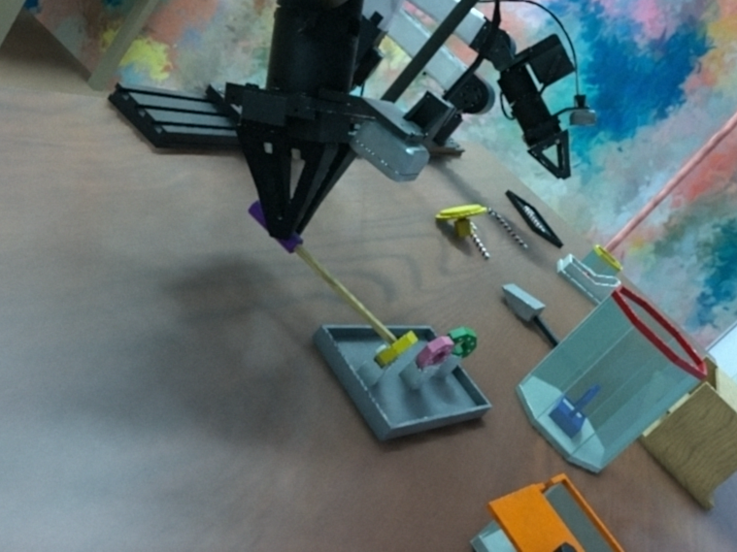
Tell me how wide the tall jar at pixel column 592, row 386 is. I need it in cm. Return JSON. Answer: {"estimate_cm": 10.7}
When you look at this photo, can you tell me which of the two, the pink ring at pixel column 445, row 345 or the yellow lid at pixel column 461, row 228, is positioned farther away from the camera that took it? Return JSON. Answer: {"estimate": "yellow lid"}
